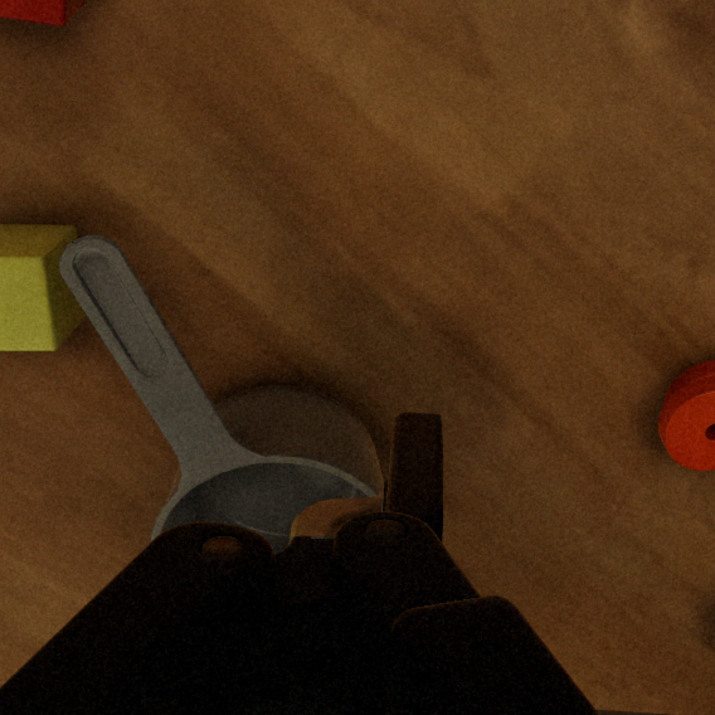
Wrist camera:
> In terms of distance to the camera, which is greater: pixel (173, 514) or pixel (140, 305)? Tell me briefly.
Probably pixel (173, 514).
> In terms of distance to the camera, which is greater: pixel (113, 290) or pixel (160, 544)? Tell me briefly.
Probably pixel (113, 290).
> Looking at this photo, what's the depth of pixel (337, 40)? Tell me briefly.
Close to 33.7 cm.
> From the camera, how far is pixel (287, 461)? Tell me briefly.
34.3 cm or so.
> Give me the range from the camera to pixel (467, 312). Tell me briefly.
About 38.6 cm from the camera.
